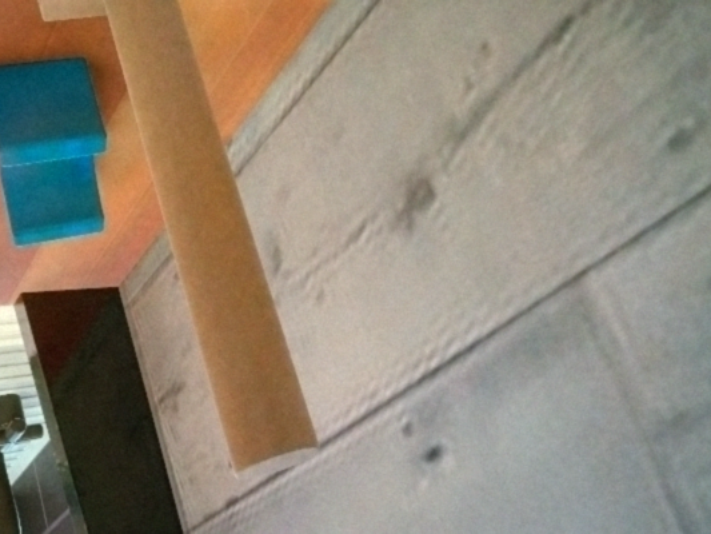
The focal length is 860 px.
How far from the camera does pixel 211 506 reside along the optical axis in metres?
0.350

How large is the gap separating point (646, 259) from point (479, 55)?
72 millimetres

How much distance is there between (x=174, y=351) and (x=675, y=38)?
252 millimetres

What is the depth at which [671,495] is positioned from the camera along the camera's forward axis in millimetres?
187

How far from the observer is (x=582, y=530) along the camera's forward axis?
0.207m

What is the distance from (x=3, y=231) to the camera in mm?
331

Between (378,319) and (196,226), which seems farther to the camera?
(378,319)

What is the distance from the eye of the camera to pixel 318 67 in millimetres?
281

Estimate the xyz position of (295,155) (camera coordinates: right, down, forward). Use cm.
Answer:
(-2.0, -3.8, 29.4)

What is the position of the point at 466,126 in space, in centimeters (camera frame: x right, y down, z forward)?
(3.0, -3.8, 23.0)

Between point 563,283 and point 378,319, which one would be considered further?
point 378,319

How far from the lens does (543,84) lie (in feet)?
0.686

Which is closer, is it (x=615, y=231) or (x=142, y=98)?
(x=142, y=98)

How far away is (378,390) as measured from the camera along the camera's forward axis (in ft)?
0.870

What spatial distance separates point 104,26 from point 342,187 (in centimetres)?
8.5

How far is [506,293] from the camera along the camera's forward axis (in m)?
0.222

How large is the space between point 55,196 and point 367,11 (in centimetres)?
11.8
